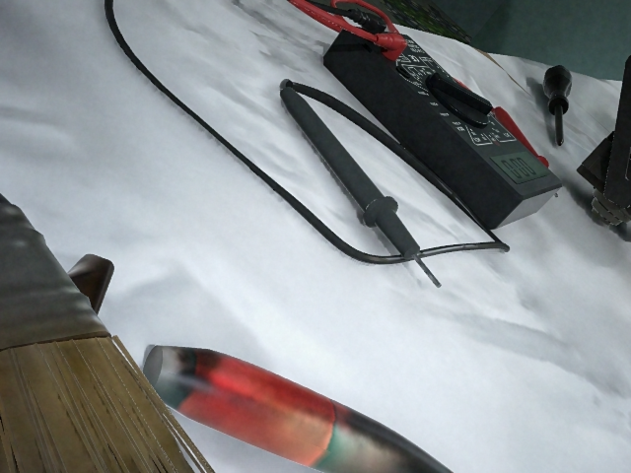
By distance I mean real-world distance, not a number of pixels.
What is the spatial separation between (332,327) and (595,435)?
0.112 meters

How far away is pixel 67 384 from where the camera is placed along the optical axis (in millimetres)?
111

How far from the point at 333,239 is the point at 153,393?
13.8 centimetres

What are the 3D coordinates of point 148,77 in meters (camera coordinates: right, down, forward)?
(-0.057, -0.054, 0.258)

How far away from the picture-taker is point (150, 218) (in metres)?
0.206

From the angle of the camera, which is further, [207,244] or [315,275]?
[315,275]

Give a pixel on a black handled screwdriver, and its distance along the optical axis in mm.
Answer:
(555, 82), 629 mm

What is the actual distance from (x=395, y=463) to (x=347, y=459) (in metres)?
0.012

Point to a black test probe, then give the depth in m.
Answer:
[342, 161], 0.284 m

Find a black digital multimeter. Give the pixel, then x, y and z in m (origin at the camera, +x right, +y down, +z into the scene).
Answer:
(397, 69), at (0.039, -0.079, 0.356)

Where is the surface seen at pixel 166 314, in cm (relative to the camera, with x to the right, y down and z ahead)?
(-3.6, 1.9, 18.2)

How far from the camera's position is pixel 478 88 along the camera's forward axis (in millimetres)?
528

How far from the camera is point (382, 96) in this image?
14.03 inches

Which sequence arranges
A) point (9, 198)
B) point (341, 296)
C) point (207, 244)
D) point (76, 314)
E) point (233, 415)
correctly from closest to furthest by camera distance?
point (76, 314), point (233, 415), point (9, 198), point (207, 244), point (341, 296)

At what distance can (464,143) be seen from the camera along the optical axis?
338 millimetres

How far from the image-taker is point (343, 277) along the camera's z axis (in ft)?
0.794

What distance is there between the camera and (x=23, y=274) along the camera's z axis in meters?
0.123

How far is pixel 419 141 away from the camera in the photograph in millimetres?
349

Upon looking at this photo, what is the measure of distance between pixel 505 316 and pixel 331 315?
9.6 cm

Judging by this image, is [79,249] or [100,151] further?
[100,151]
